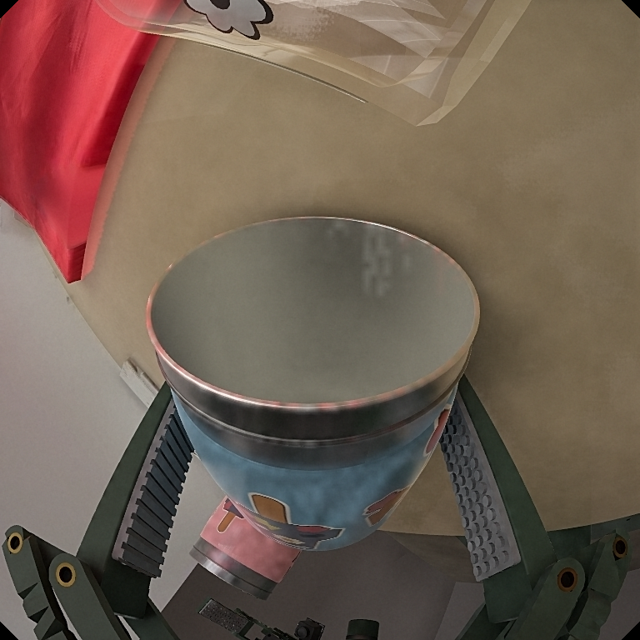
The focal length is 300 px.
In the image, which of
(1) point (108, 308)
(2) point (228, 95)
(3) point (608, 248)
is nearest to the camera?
(3) point (608, 248)

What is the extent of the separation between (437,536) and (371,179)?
1.999 meters

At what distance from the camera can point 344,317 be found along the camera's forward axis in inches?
4.82

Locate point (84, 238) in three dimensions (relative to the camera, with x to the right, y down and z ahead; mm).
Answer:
(-207, -71, 203)

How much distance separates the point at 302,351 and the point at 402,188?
82 mm

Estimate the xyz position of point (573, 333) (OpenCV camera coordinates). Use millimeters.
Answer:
(92, 5, 83)

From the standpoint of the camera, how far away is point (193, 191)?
0.126m

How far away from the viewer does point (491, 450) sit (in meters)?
0.068

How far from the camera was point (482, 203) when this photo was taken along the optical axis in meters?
0.078

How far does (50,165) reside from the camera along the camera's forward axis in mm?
137

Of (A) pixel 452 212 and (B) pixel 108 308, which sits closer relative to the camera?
(A) pixel 452 212

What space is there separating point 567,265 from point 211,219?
0.146 meters

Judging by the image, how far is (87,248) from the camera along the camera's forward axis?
0.218 meters

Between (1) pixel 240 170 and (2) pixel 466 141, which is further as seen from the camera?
(1) pixel 240 170

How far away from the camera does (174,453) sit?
79 mm

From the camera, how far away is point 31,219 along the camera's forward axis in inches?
8.17

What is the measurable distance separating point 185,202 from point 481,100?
13.3cm
